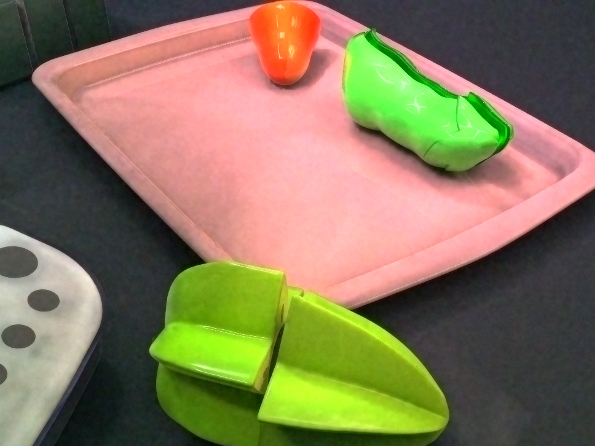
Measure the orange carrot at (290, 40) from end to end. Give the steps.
True size: about 3.7 cm
Edge pixels: (276, 1), (302, 75)
Apparent size = sqrt((302 - 276)^2 + (75 - 1)^2) = 78 px
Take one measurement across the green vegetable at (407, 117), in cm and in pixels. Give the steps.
True size: about 2.5 cm
Edge pixels: (392, 140), (428, 86)
Apparent size = sqrt((428 - 392)^2 + (140 - 86)^2) = 65 px
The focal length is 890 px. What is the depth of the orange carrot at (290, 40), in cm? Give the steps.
Distance = focal length * true size / apparent size = 890 * 3.7 / 78 = 42.2 cm
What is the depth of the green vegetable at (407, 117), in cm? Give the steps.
Distance = focal length * true size / apparent size = 890 * 2.5 / 65 = 34.2 cm
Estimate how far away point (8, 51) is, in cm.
40.0
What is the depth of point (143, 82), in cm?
40.7
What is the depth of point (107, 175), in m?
0.35
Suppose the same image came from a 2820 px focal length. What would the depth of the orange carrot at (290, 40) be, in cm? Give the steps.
Distance = focal length * true size / apparent size = 2820 * 3.7 / 78 = 133.8 cm
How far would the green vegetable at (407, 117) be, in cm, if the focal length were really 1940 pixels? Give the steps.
Distance = focal length * true size / apparent size = 1940 * 2.5 / 65 = 74.6 cm
